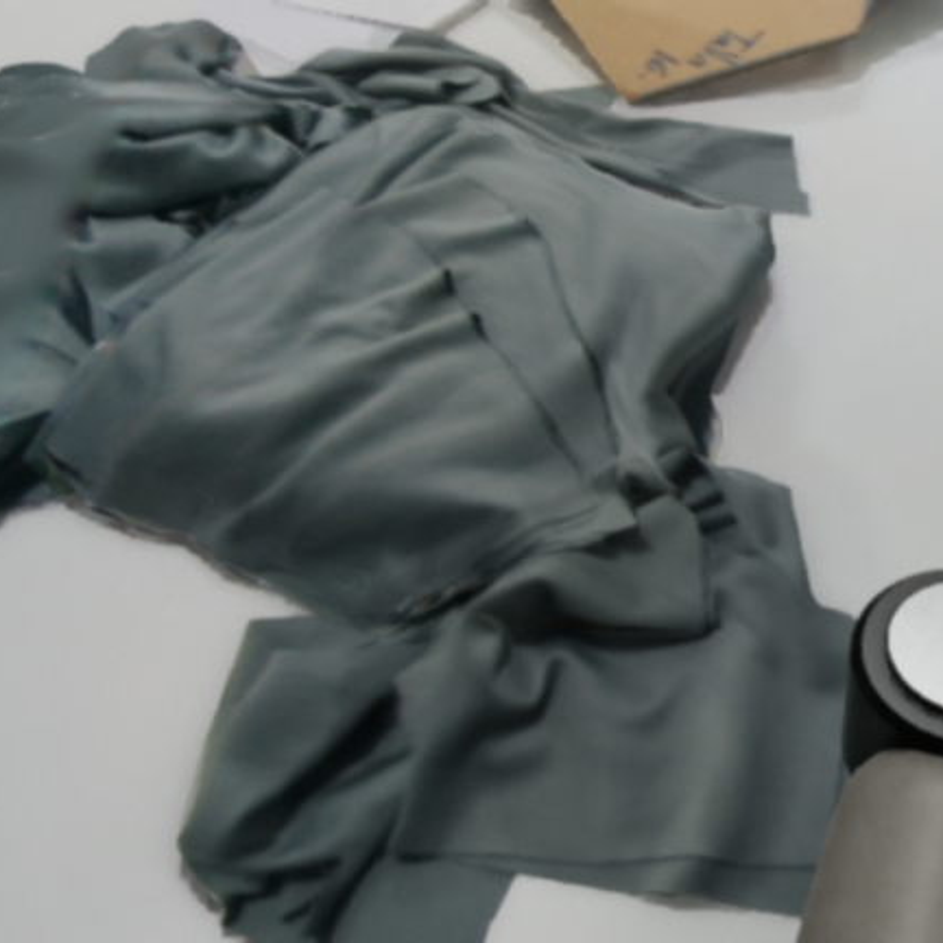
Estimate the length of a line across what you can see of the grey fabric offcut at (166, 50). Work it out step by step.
Physical size ≈ 8.6 cm
Edges: (100, 48), (248, 54)
Size in pixels = √((248 - 100)² + (54 - 48)²) = 148 px
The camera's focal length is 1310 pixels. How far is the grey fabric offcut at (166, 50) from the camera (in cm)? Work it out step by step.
Depth = focal length × physical size / size in pixels = 1310 × 8.6 / 148 = 76.1 cm
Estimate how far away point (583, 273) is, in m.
0.60
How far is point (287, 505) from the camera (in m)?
0.53
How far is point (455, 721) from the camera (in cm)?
46.7
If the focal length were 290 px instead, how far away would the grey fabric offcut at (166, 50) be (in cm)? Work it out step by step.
Depth = focal length × physical size / size in pixels = 290 × 8.6 / 148 = 16.9 cm
